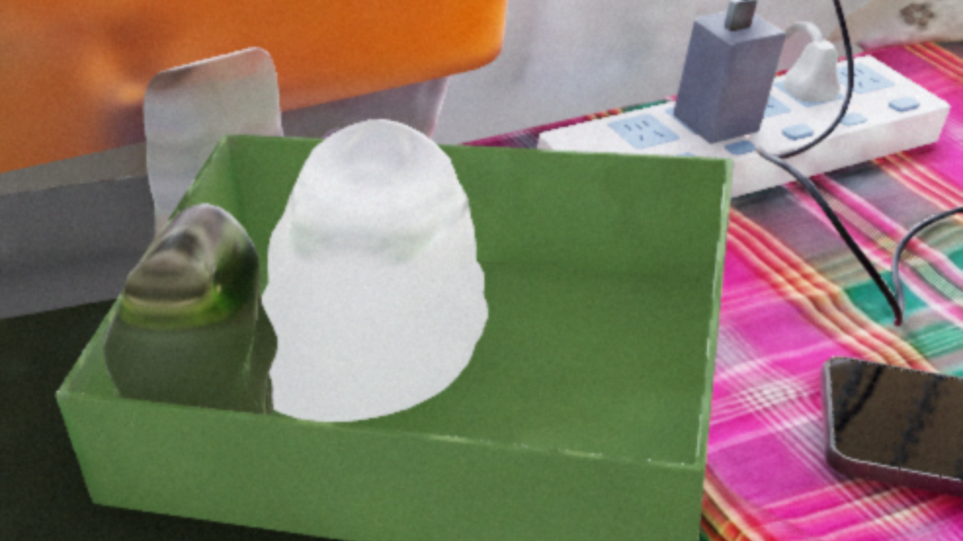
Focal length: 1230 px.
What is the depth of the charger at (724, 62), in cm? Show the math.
True size ~ 5.2 cm
Opposite edges: (687, 52), (775, 77)
Size in pixels = sqrt((775 - 687)**2 + (77 - 52)**2) = 91 px
Depth = focal length * true size / size in pixels = 1230 * 5.2 / 91 = 70.3 cm
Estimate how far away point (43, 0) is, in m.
0.463
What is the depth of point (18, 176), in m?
0.513
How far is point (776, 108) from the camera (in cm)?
77.7
